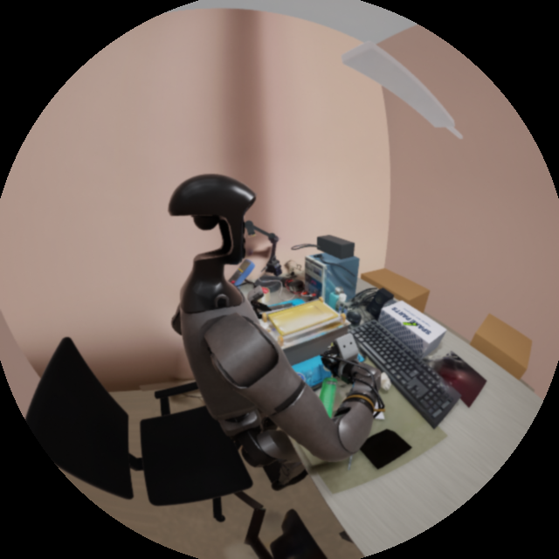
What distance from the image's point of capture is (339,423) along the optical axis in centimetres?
21.6

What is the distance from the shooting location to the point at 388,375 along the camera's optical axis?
0.478m

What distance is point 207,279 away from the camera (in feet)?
0.972

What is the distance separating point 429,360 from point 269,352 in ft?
1.979

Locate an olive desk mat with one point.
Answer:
[410, 417]

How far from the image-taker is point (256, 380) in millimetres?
210

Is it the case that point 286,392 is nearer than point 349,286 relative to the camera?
Yes

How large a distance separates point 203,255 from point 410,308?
740mm

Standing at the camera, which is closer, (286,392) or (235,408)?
(286,392)

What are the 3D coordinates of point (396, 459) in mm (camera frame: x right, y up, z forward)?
(254, -392, 255)

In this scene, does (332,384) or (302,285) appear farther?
(302,285)

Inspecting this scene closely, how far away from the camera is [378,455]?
0.274 m

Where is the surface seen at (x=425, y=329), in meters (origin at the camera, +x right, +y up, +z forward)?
(0.494, -0.169, 0.536)

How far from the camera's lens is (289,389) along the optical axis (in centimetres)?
20.1

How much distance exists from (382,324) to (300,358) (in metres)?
0.360

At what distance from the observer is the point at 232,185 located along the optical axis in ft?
0.843

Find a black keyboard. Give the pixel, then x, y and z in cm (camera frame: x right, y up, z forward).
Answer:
[398,355], at (37.8, -24.2, 52.5)

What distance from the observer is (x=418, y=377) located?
17.00 inches

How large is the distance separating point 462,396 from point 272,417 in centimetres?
57.2
